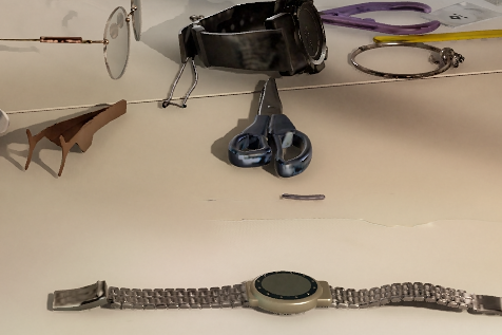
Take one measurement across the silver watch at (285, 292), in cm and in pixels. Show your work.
True size ≈ 19.5 cm
Edges: (60, 290), (475, 294)
Size in pixels = √((475 − 60)² + (294 − 290)²) = 415 px
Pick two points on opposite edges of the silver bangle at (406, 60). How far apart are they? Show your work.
True size ≈ 7.5 cm
Edges: (350, 60), (463, 60)
Size in pixels = 463 − 350 = 113 px
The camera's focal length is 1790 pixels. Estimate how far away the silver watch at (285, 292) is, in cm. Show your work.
Distance = focal length × true size ÷ size in pixels = 1790 × 19.5 ÷ 415 = 84.1 cm
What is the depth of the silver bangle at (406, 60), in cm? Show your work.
Distance = focal length × true size ÷ size in pixels = 1790 × 7.5 ÷ 113 = 118.8 cm
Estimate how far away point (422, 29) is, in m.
1.204
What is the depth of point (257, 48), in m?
1.099
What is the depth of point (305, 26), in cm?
112.1
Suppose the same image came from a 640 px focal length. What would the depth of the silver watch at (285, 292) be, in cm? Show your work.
Distance = focal length × true size ÷ size in pixels = 640 × 19.5 ÷ 415 = 30.1 cm
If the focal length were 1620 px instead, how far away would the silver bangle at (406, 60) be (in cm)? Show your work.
Distance = focal length × true size ÷ size in pixels = 1620 × 7.5 ÷ 113 = 107.5 cm
